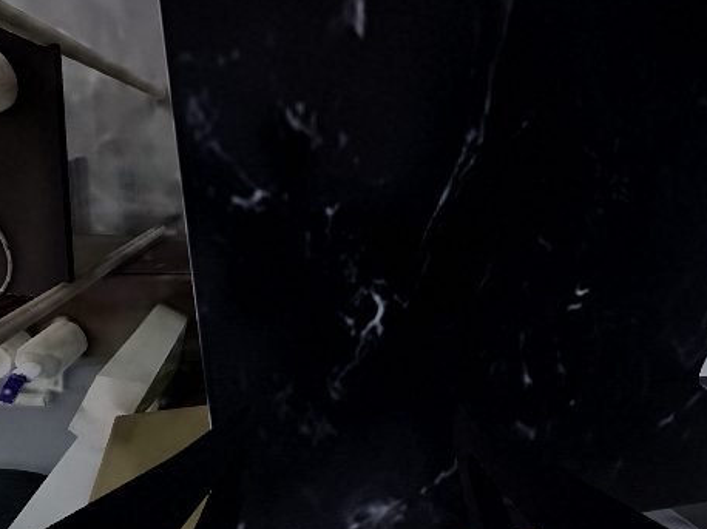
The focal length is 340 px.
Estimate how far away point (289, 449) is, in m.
0.174
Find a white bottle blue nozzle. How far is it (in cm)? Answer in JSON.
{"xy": [62, 340], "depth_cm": 61.4}
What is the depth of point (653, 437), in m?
0.229
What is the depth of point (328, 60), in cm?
11.5
